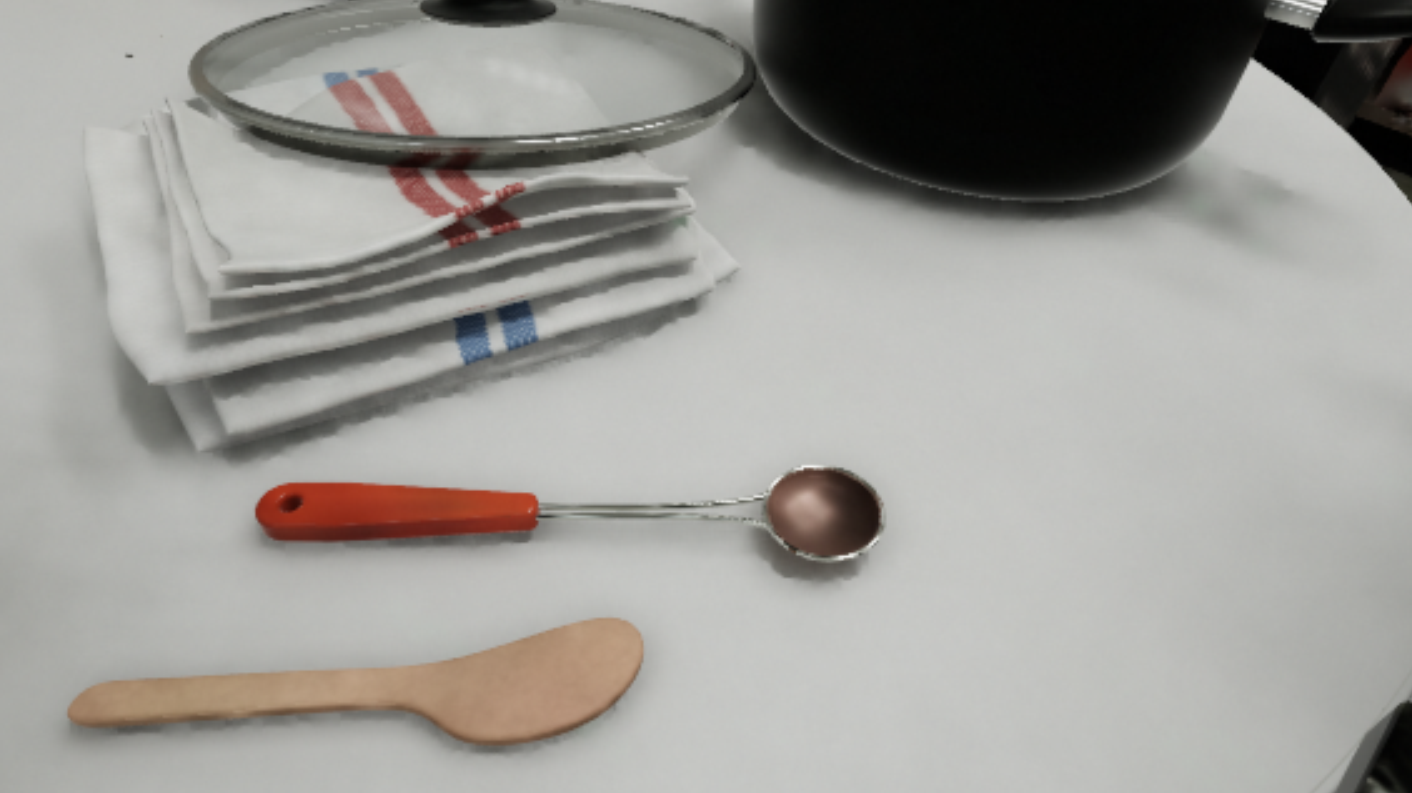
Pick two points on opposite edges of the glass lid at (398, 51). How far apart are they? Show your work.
True size: about 24.7 cm
Edges: (197, 51), (747, 51)
Size in pixels = 747 - 197 = 550 px
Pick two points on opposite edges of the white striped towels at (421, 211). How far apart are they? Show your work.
True size: about 18.0 cm
Edges: (107, 295), (642, 152)
Size in pixels = sqrt((642 - 107)^2 + (295 - 152)^2) = 554 px
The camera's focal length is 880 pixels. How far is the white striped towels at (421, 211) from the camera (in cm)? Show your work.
Distance from the camera = focal length * true size / size in pixels = 880 * 18.0 / 554 = 28.6 cm
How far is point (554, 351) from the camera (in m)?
0.29
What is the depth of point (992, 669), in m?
0.23
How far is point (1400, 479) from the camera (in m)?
0.29
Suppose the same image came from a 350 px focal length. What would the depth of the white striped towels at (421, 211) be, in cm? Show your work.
Distance from the camera = focal length * true size / size in pixels = 350 * 18.0 / 554 = 11.4 cm
